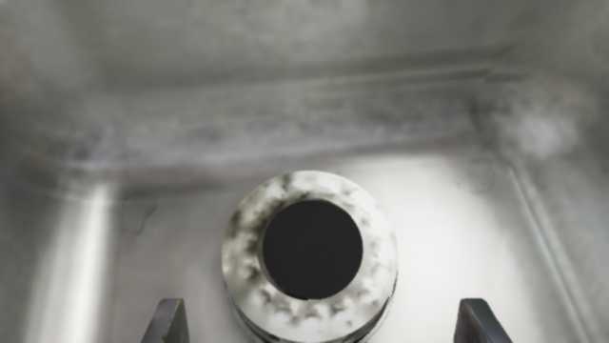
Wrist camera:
In a straight line, how far is the sink drain strainer from the fingertips? Measure in centimetres.
2.2 cm
In a straight line, how far is the spot at 486,99 from the fingertips? Measure in centimetres.
15.5 cm
In a straight line, how far is the spot at 593,257 from the fingertips? Measure in centimetres.
14.4 cm
